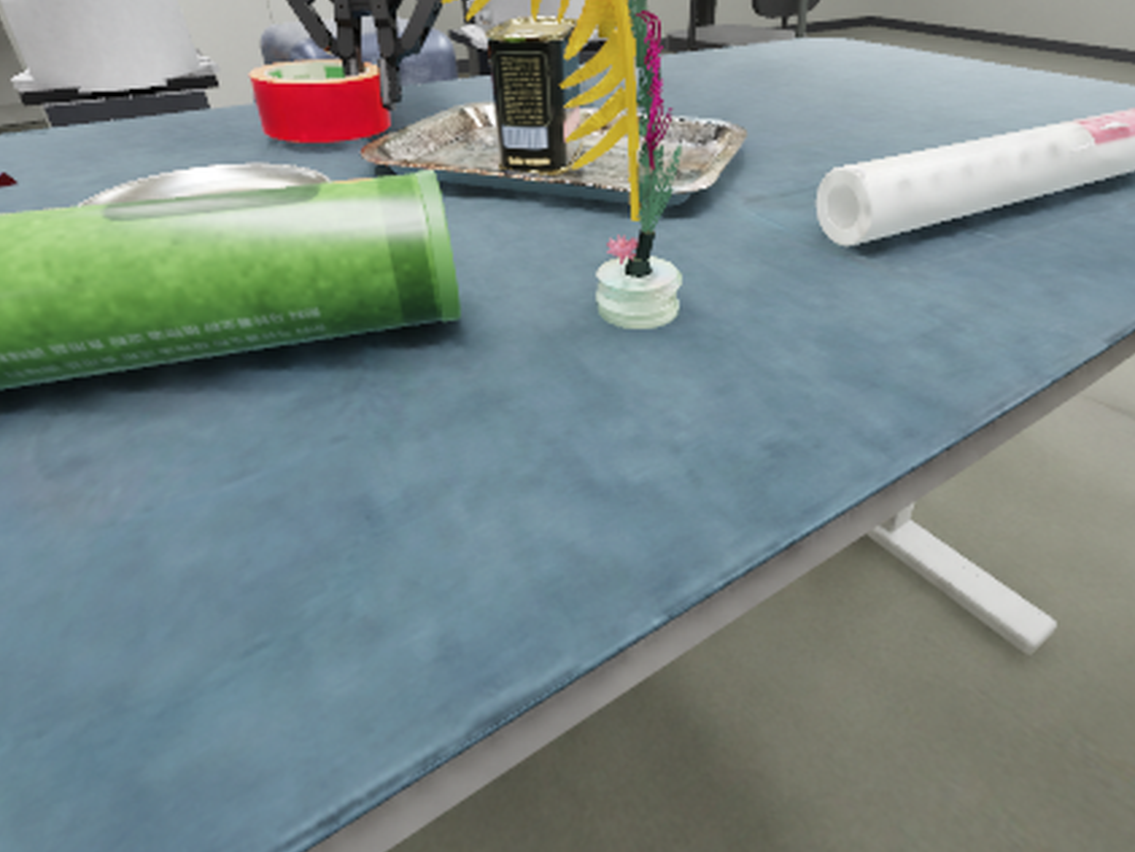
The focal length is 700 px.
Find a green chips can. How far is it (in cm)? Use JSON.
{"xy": [351, 268], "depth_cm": 27.5}
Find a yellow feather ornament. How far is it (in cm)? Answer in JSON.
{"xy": [651, 287], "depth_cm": 31.4}
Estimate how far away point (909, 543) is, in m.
1.132
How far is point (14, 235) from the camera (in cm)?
24.7
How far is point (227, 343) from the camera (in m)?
0.278
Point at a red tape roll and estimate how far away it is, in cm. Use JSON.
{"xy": [297, 109], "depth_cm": 54.1}
